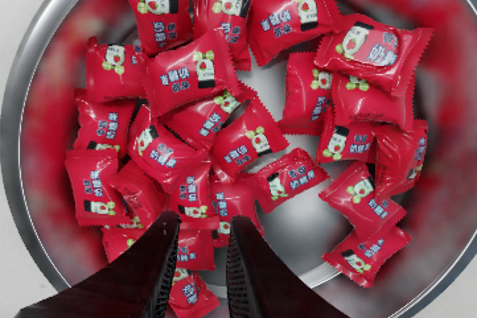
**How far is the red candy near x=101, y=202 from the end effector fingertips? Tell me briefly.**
7.0 cm in a straight line.

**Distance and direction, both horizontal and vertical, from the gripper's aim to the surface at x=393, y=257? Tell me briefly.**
Shift 10.8 cm right and 5.1 cm down.

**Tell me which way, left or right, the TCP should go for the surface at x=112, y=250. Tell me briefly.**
Left, judging by the image.

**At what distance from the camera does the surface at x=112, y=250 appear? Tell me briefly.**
It's 18.6 cm away.

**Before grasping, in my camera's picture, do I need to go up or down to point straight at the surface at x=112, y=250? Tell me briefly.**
Down from the camera's view.

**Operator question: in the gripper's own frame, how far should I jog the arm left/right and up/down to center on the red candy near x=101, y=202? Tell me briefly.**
It's 5.4 cm left and 1.1 cm down.

